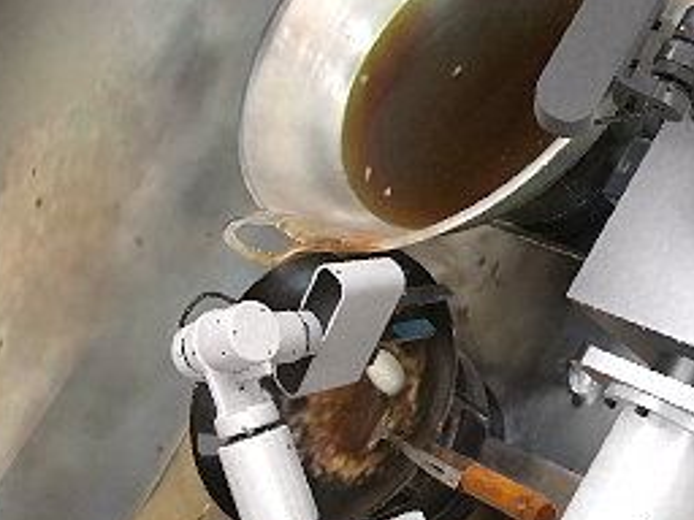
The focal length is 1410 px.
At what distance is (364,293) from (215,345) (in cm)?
19.6

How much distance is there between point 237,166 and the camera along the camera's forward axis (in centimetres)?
217.9

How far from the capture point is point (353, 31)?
197.9cm

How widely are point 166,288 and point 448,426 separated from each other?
551 mm

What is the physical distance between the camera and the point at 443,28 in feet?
6.245

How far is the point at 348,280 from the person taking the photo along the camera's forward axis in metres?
1.415

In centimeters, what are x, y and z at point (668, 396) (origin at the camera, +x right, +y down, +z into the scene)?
(22.7, 9.7, 99.4)

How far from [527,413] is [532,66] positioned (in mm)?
440

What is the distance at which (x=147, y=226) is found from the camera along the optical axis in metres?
2.109

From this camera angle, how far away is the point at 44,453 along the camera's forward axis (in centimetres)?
210.4

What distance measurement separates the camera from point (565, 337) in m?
1.836

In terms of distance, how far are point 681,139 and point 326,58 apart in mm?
956

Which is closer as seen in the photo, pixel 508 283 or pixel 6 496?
pixel 508 283

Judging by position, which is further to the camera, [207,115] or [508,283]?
[207,115]

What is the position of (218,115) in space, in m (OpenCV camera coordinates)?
(-0.193, -0.216, 2.133)

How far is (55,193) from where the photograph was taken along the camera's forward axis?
6.564 ft

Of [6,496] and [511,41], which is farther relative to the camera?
[6,496]

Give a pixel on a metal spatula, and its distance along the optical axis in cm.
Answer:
(370,421), 177.4 cm
